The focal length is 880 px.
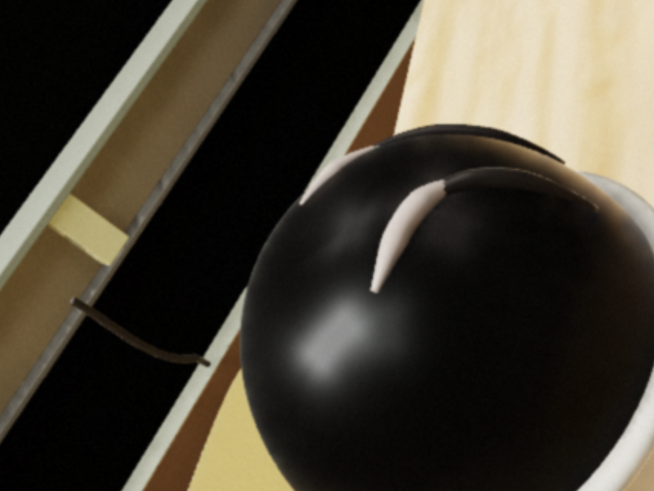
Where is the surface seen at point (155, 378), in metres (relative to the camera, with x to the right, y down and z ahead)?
(-0.241, 0.187, 1.257)

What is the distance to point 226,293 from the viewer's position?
1314 mm

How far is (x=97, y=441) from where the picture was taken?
47.73 inches

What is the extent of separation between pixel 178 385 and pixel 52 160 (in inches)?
14.28

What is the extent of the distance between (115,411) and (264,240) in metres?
0.330

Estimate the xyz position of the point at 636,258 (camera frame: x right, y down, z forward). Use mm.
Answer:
(53, 2, 151)

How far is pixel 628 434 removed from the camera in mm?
141

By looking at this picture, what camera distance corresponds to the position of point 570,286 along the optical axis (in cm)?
14.0

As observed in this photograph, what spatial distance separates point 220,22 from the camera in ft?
4.136

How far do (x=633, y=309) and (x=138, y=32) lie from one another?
120.9 centimetres

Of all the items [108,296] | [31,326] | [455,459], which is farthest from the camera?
[108,296]

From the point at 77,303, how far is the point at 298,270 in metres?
1.015

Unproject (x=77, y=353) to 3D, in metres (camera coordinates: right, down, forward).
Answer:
(-0.332, 0.144, 1.188)

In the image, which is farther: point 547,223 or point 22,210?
point 22,210

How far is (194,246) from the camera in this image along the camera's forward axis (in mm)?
1278

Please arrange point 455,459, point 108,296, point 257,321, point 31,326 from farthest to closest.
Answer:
point 108,296
point 31,326
point 257,321
point 455,459

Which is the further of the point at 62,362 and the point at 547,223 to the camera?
the point at 62,362

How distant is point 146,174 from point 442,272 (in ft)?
3.637

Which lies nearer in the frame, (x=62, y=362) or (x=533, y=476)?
(x=533, y=476)

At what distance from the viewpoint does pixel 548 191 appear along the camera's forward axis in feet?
0.489

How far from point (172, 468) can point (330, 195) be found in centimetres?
113.6

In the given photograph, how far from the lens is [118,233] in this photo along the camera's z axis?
116.5 cm

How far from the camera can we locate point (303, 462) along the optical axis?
0.500 feet
